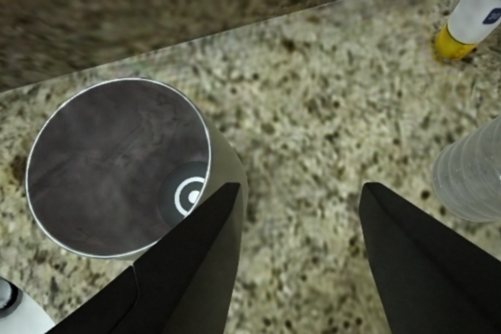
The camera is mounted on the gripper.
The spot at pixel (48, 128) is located 12.0 cm from the end effector's fingertips.
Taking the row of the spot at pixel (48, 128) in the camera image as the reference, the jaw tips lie below it.
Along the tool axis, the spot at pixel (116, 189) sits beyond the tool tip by 8.4 cm.
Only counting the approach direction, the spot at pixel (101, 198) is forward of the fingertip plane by 6.7 cm.
